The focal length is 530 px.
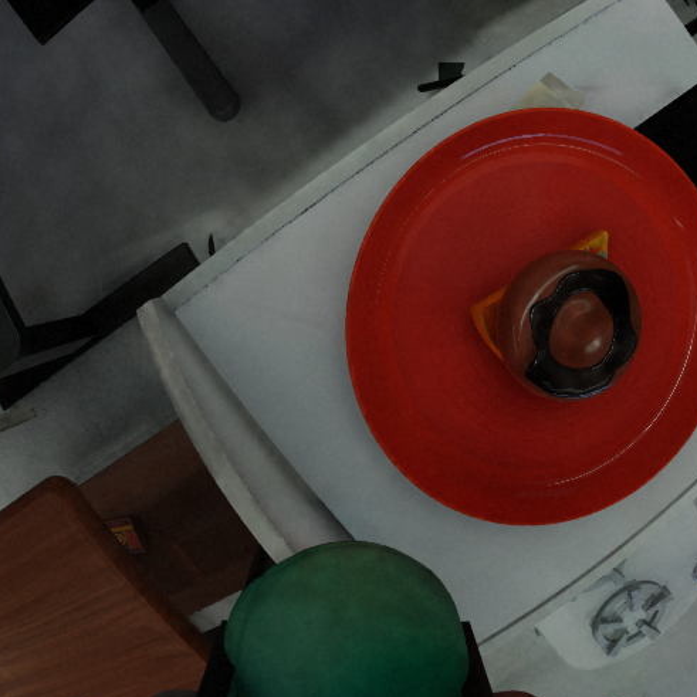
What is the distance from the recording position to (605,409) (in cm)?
23.3

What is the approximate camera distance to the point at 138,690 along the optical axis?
14.09 inches

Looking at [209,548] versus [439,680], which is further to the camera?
[209,548]

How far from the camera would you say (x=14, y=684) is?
0.362 m

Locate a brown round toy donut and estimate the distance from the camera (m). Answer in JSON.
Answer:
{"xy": [557, 339], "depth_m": 0.186}

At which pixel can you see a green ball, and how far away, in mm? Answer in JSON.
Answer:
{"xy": [361, 621], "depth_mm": 99}

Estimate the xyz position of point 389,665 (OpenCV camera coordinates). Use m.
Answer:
(0.008, 0.063, 0.093)

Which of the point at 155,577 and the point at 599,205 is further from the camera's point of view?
the point at 155,577

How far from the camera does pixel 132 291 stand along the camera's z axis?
1.001m

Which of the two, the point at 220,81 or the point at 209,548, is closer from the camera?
the point at 220,81

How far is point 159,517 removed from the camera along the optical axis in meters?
1.068

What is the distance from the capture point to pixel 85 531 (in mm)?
332

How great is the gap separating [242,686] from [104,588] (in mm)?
302

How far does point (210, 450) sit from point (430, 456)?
0.097 metres

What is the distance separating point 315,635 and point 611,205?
215mm

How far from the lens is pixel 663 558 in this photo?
0.670 m

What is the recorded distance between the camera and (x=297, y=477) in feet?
0.823

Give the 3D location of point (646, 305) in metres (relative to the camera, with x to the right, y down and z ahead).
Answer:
(0.142, -0.018, 0.225)

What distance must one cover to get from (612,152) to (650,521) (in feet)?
0.636
